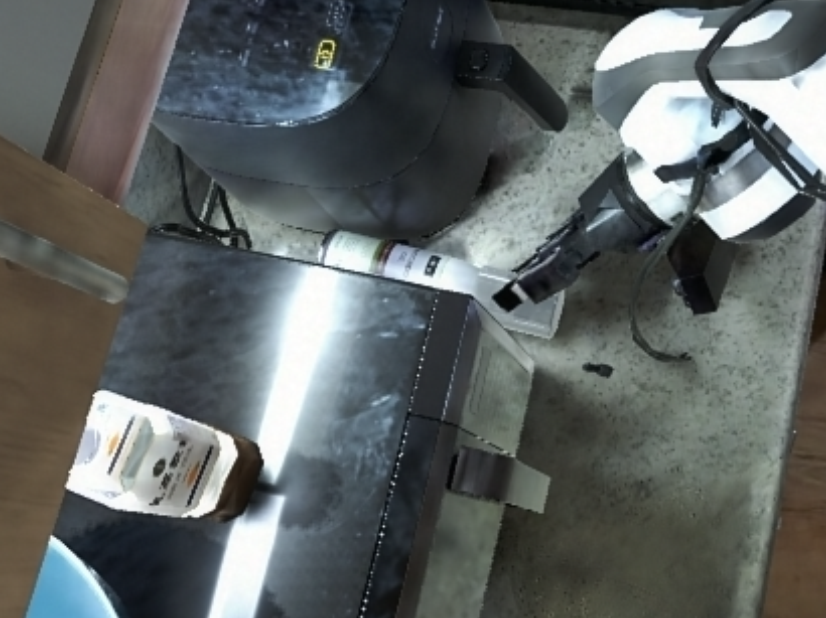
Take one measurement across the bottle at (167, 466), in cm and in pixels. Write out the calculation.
Actual size ≈ 5.8 cm
Opposite edges: (153, 512), (183, 416)
Size in the image = √((183 - 153)² + (512 - 416)²) = 101 px
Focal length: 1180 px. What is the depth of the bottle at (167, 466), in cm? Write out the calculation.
Depth = focal length × actual size / size in the image = 1180 × 5.8 / 101 = 67.8 cm
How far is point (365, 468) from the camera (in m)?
0.805
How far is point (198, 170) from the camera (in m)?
1.182
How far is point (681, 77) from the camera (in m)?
0.740
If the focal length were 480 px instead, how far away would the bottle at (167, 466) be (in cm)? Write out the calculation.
Depth = focal length × actual size / size in the image = 480 × 5.8 / 101 = 27.6 cm
